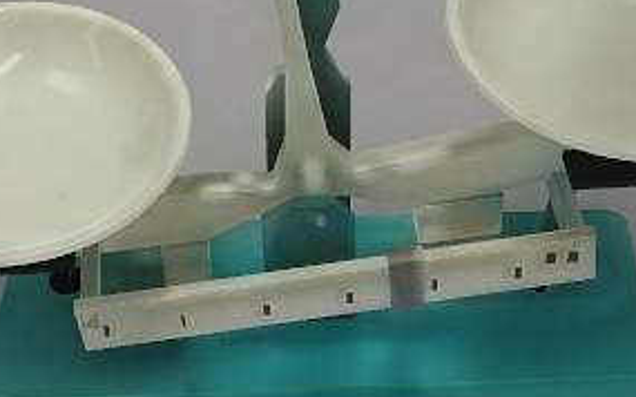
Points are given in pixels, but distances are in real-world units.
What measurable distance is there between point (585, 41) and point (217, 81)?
0.482 feet

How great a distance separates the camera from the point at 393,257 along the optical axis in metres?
0.240

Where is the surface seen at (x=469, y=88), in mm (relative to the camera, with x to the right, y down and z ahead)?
(46, -34, 362)

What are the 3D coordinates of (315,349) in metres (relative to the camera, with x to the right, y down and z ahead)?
(-0.001, 0.035, 0.272)

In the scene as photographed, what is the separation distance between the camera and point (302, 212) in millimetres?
246

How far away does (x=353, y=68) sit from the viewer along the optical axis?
36.6 cm

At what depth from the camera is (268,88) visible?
24.1cm

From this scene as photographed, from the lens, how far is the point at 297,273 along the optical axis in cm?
24.2

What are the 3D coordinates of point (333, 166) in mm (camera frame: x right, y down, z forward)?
(3, -7, 245)

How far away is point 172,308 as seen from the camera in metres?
0.245

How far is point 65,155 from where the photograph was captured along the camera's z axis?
0.784 feet

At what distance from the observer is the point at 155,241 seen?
0.257 m

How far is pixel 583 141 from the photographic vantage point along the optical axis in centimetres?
20.5
